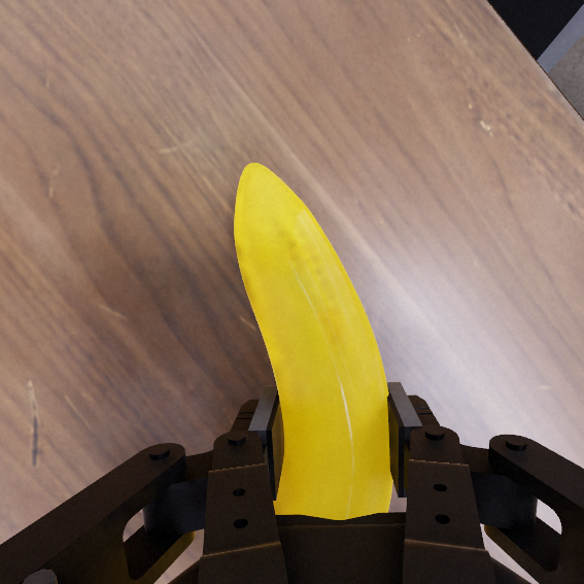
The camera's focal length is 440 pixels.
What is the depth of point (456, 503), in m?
0.078
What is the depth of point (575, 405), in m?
0.194
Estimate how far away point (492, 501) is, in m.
0.105
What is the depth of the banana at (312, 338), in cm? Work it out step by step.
Real size: about 3.4 cm
Edges: (265, 346), (372, 330)
Size in pixels = sqrt((372 - 265)^2 + (346 - 330)^2) = 108 px
Distance = focal length * real size / size in pixels = 440 * 3.4 / 108 = 13.9 cm
